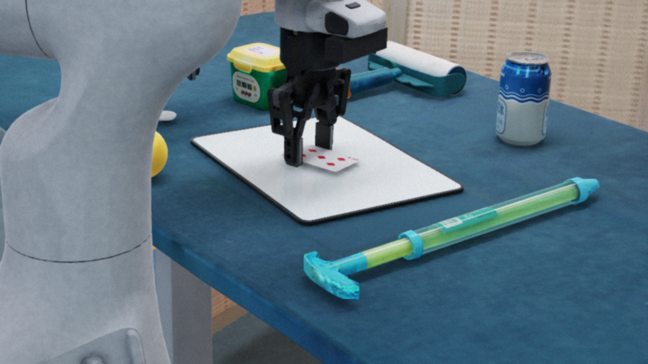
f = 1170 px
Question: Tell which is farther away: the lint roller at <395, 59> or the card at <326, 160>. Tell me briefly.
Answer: The farther one is the lint roller.

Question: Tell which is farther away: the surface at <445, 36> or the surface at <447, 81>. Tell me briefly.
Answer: The farther one is the surface at <445, 36>.

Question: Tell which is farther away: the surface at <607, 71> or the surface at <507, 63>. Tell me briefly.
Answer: The farther one is the surface at <607, 71>.

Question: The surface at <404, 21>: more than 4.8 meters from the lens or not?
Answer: No.

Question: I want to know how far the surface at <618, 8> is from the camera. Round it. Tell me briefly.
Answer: Approximately 2.0 meters.

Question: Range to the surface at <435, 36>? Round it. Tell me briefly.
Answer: About 2.1 meters from the camera.

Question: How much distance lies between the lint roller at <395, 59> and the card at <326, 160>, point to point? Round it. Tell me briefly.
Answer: ~0.4 meters

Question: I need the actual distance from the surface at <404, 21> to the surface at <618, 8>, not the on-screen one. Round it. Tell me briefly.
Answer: They're about 0.4 meters apart.

